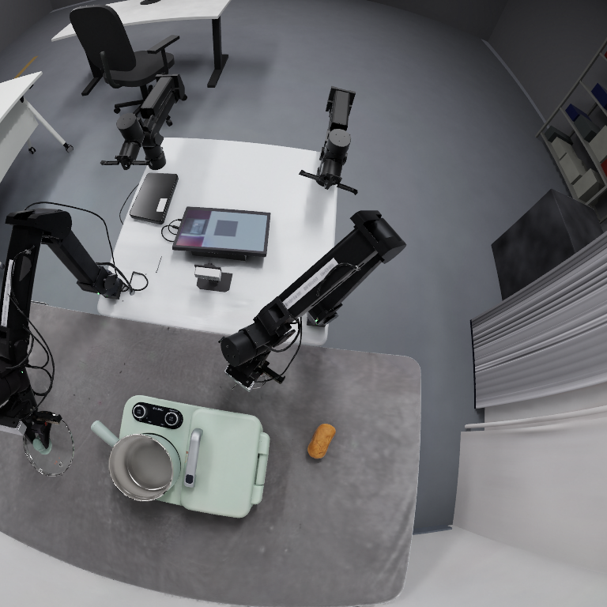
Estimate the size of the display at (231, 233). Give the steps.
Physical span ≈ 27.3 cm
Endpoints: (178, 228), (268, 237)
Span in the image = √((268 − 178)² + (237 − 228)²) = 90 px
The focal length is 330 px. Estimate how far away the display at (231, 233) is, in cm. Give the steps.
Depth = focal length × physical span / span in the image = 330 × 27.3 / 90 = 100.1 cm
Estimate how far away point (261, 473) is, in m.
0.705
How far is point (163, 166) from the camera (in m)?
1.057
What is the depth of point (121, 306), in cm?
89.6
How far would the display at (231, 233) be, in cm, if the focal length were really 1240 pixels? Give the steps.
Depth = focal length × physical span / span in the image = 1240 × 27.3 / 90 = 376.1 cm
